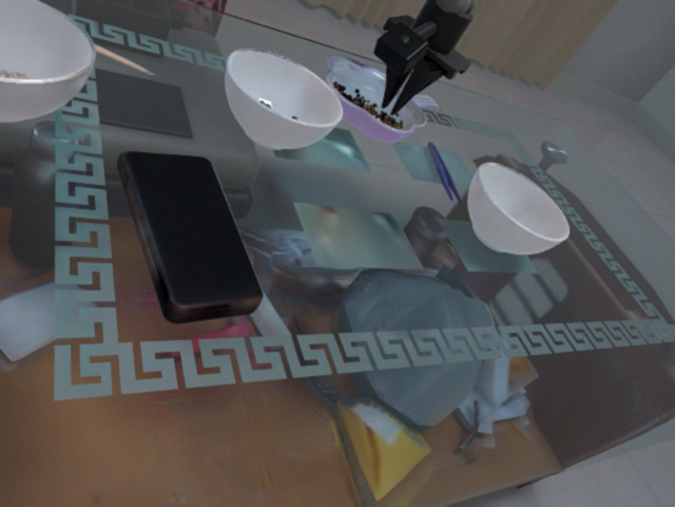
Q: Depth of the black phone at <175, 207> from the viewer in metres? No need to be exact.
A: 0.38
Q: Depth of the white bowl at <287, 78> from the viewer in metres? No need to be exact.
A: 0.54
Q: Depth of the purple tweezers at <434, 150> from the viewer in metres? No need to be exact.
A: 0.66
